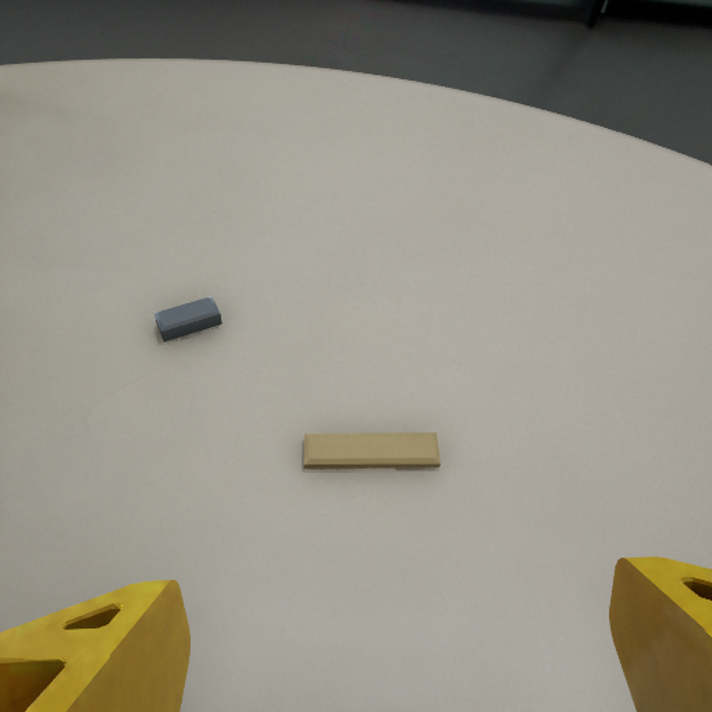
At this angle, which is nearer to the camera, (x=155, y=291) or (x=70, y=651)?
(x=70, y=651)

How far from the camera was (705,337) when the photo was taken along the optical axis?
0.784 feet

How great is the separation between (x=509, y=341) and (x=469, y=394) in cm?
2.9

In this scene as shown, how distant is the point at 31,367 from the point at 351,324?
0.352 ft

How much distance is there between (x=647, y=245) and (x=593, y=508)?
0.13 metres

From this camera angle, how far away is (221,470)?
0.19m

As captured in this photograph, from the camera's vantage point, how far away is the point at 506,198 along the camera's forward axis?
0.930ft

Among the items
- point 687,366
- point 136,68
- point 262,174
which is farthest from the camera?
point 136,68

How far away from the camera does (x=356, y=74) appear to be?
1.120 feet

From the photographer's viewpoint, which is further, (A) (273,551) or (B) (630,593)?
(A) (273,551)

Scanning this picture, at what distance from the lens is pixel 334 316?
0.23 meters

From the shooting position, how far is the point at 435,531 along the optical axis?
0.19 metres

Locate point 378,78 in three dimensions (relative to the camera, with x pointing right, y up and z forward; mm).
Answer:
(12, 144, 340)

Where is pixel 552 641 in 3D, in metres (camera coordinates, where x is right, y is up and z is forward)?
(0.051, -0.074, 0.169)

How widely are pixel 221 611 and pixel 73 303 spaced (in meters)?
0.12

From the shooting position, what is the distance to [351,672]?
0.532 ft

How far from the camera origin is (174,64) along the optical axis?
1.106ft
